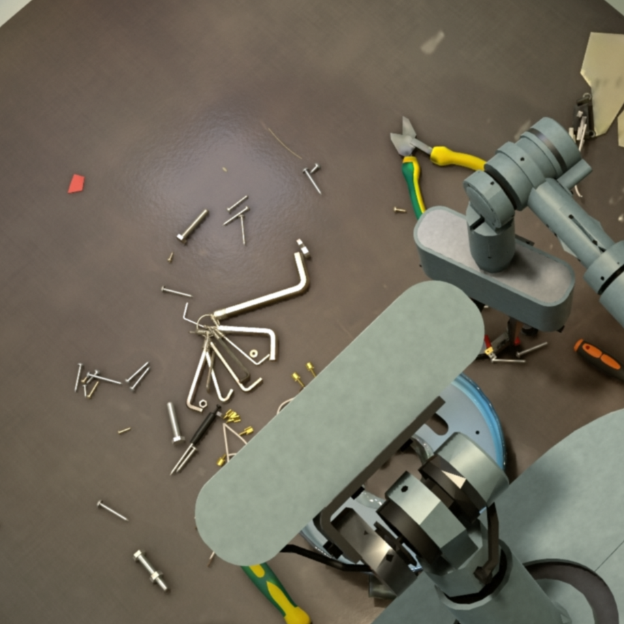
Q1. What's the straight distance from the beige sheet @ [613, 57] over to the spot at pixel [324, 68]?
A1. approximately 0.34 metres

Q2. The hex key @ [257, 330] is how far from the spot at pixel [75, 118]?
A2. approximately 0.36 metres

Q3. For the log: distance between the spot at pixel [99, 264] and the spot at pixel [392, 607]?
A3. approximately 1.05 metres

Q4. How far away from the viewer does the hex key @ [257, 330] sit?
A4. approximately 1.71 metres

